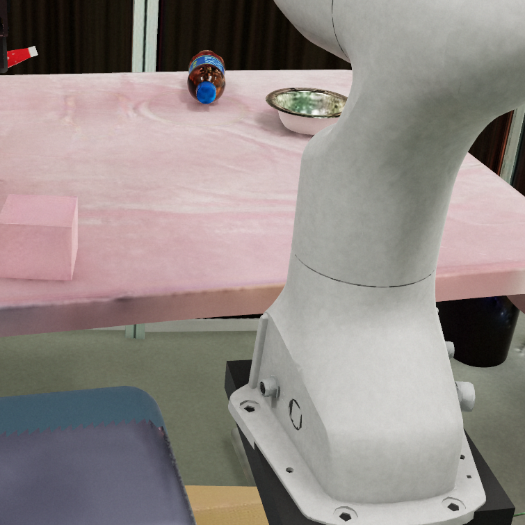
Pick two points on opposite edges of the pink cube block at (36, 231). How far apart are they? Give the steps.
Physical span ≈ 9.0 cm
Endpoints: (35, 279), (38, 195)
Span in the image = √((38 - 35)² + (279 - 195)²) = 84 px
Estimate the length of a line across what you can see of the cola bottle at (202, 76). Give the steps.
Physical span ≈ 5.4 cm
Endpoints: (188, 76), (224, 76)
Span in the image = 224 - 188 = 36 px
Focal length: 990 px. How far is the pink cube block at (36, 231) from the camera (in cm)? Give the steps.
Depth = focal length × physical span / span in the image = 990 × 9.0 / 84 = 106.1 cm
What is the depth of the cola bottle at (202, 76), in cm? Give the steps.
Depth = focal length × physical span / span in the image = 990 × 5.4 / 36 = 148.5 cm
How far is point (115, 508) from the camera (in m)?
0.664
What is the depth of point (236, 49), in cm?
197.6
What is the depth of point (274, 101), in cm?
142.0
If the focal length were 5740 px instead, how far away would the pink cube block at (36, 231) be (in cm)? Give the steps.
Depth = focal length × physical span / span in the image = 5740 × 9.0 / 84 = 615.0 cm
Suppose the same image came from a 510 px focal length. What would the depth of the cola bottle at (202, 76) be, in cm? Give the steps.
Depth = focal length × physical span / span in the image = 510 × 5.4 / 36 = 76.5 cm
